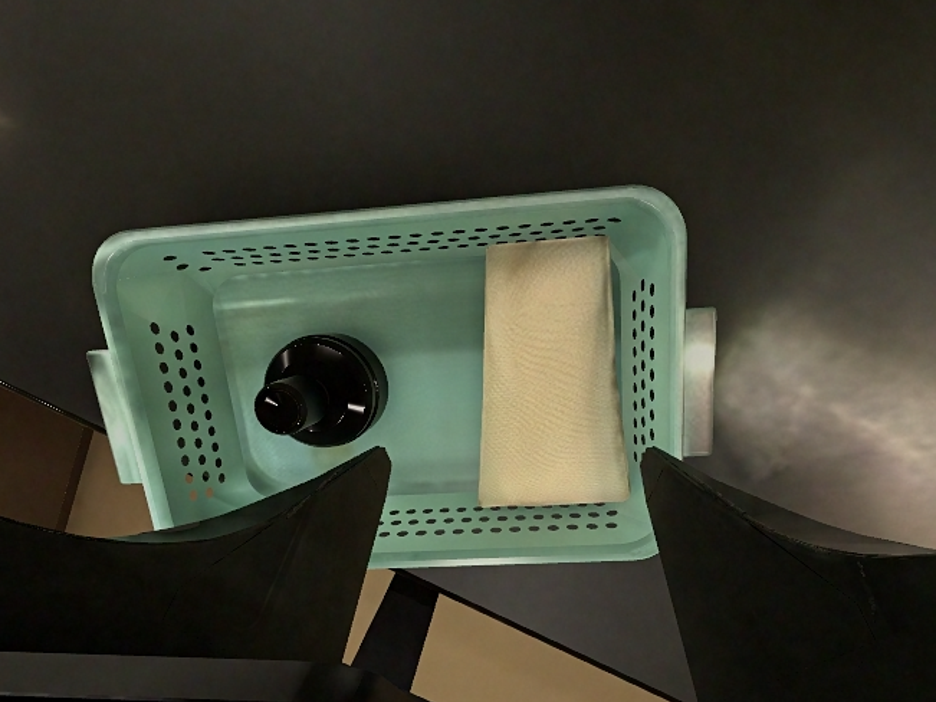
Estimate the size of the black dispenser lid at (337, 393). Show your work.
Actual size ≈ 6.6 cm
Opposite edges: (267, 369), (383, 409)
Apparent size = √((383 - 267)² + (409 - 369)²) = 123 px
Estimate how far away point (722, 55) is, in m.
0.231
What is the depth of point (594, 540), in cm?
23.6
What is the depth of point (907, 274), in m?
0.248
